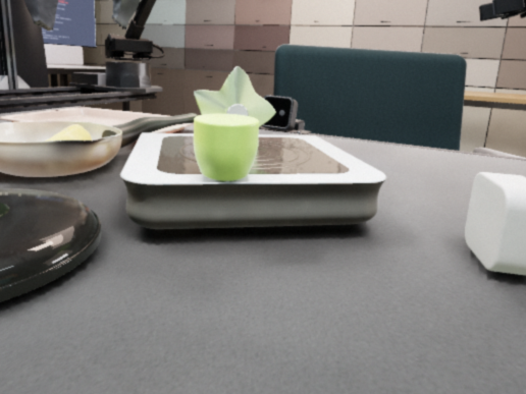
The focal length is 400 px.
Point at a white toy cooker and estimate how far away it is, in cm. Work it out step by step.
Location: (172, 186)
Endpoints: (124, 181), (384, 181)
Size in the image = 384 − 124 = 260 px
Actual size ≈ 13.7 cm
Depth = focal length × actual size ÷ size in the image = 400 × 13.7 ÷ 260 = 21.1 cm
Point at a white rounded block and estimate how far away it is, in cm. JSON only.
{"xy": [505, 208], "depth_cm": 17.9}
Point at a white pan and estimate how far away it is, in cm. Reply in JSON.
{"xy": [48, 157], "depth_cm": 28.3}
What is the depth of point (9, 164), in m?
0.282
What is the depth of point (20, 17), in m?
0.840
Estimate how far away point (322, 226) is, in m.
0.241
